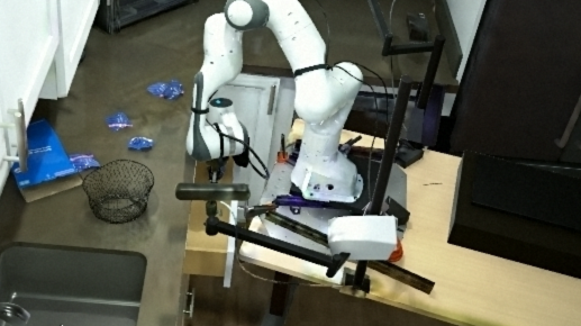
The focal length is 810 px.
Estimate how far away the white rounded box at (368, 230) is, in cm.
200.1
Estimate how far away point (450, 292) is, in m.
2.27
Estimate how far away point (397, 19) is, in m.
3.30
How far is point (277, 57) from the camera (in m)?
2.98
